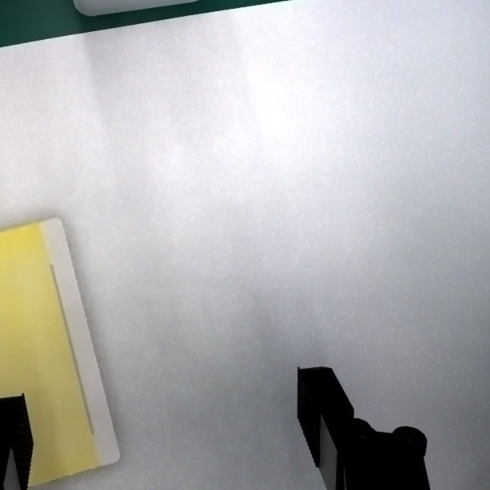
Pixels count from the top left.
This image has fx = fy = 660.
> how far is pixel x=1, y=130 off the gripper centerline, left or right?
2 in left
> left or right of the jaws: pixel x=108, y=85
left
> Work out where to send the fingers, relative to themselves, to reach pixel x=246, y=448.
1 in right; 2 in down; 1 in forward
> Vertically, in the gripper's view, how far is pixel x=1, y=130 from the jaws' center line?
2 in up
> gripper pushed 2 in where it points... still short of pixel x=108, y=85? True or false?
true
